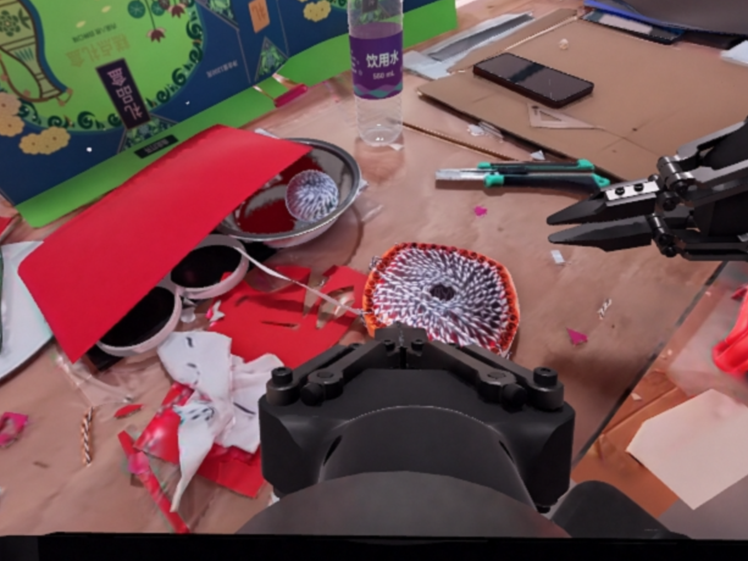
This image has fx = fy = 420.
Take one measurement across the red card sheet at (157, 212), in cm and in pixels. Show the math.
True span: about 29.6 cm
Edges: (43, 315), (249, 130)
Span in the image = sqrt((249 - 43)^2 + (315 - 130)^2) = 277 px
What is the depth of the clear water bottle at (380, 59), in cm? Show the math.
True span: about 6.0 cm
Edges: (350, 59), (402, 59)
Span in the image = 402 - 350 = 52 px
Distance = focal length * true span / span in the image = 420 * 6.0 / 52 = 48.5 cm
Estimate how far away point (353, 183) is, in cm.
42.0
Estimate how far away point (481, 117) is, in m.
0.560
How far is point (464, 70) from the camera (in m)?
0.665
